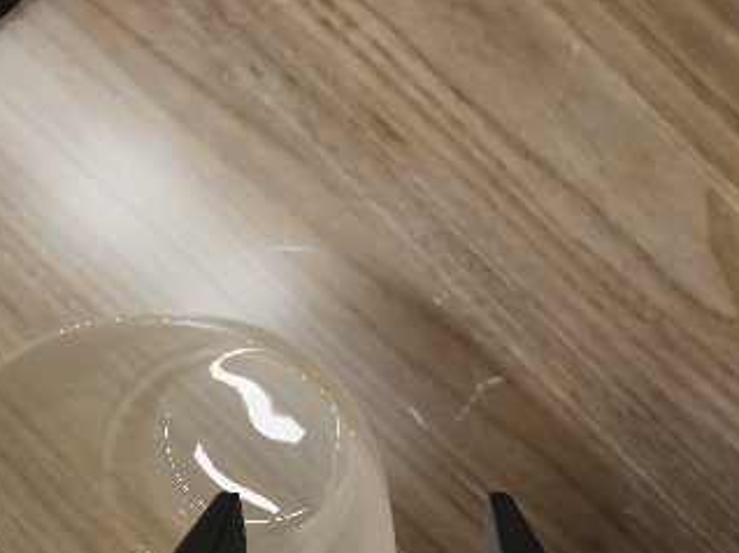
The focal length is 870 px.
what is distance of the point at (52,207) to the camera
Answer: Approximately 27.0 centimeters.
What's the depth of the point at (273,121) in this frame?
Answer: Approximately 26.5 centimeters.
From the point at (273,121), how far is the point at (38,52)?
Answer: Approximately 7.6 centimeters.
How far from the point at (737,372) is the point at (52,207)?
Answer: Approximately 21.6 centimeters.
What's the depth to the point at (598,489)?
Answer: Approximately 26.4 centimeters.
